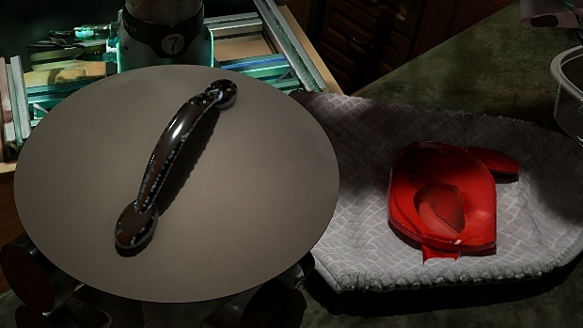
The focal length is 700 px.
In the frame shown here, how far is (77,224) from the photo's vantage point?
35.1 centimetres

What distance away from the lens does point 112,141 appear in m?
0.388

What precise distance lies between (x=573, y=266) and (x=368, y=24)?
115.6cm

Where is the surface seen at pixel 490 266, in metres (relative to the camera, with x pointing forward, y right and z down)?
(0.747, 0.208, 0.107)

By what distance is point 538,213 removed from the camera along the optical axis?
857 mm

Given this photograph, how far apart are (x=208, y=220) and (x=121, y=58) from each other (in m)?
0.728

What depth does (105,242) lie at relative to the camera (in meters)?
0.345

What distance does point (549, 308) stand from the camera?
2.504 feet

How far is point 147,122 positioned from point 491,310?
19.40 inches

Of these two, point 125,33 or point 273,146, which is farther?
point 125,33

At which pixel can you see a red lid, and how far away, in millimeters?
(449, 215), 820 millimeters

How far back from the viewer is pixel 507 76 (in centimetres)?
105.9

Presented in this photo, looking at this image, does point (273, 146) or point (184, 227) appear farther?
point (273, 146)

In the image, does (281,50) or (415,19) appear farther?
(415,19)

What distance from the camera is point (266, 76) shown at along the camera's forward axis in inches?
46.79

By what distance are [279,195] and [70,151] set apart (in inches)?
4.65

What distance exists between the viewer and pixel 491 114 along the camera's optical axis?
99.0 cm

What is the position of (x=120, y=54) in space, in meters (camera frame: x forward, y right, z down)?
(1.026, -0.253, -0.162)
